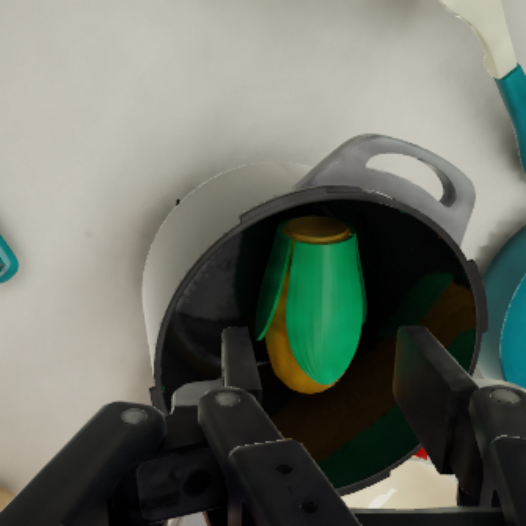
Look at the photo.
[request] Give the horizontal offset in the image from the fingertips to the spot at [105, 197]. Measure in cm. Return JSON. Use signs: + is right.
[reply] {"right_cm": -7.4}
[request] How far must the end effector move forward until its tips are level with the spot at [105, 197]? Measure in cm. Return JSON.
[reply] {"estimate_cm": 10.8}
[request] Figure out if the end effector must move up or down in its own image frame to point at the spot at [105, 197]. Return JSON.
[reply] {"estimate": "up"}
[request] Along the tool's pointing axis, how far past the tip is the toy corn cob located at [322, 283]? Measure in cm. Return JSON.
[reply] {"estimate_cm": 7.1}
